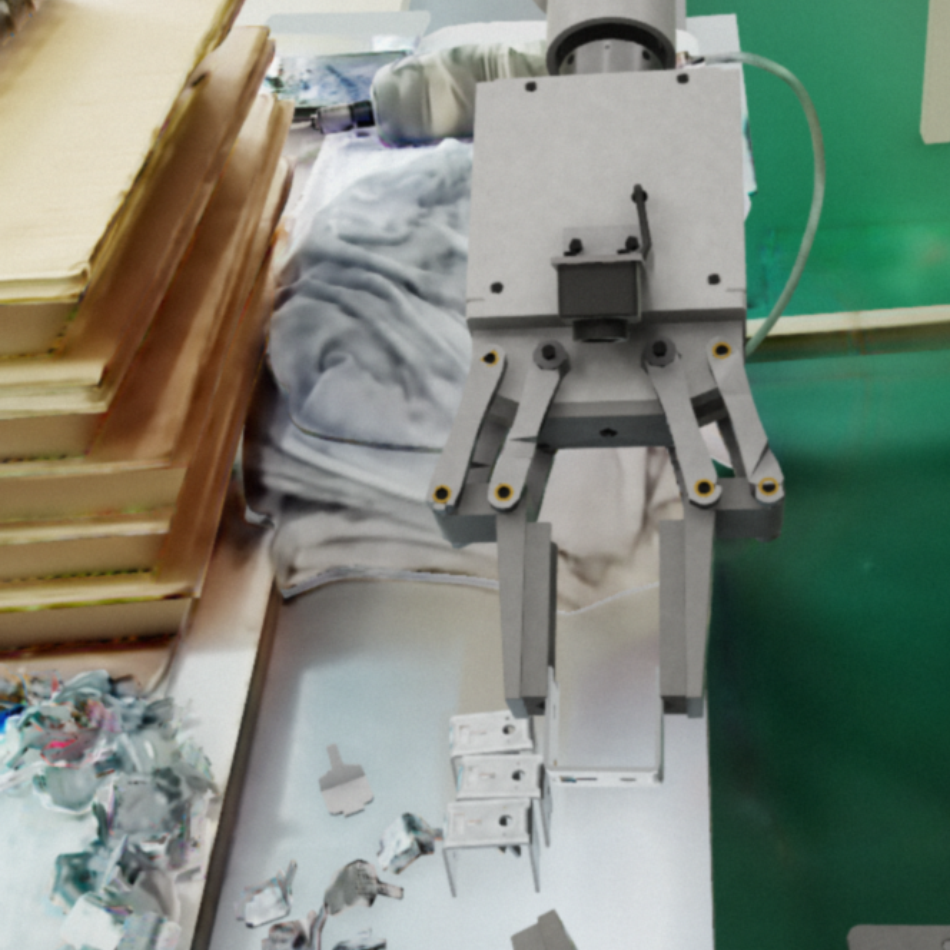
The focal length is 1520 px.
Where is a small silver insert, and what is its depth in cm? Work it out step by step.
Position in the image: (263, 909)
Edge pixels: (236, 919), (291, 887)
Apparent size = √((291 − 236)² + (919 − 887)²) = 64 px
True size ≈ 2.5 cm
Distance from the camera = focal length × true size / apparent size = 1520 × 2.5 / 64 = 59.4 cm
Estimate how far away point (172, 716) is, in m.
0.630
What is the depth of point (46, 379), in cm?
55.6
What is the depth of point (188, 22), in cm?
70.5
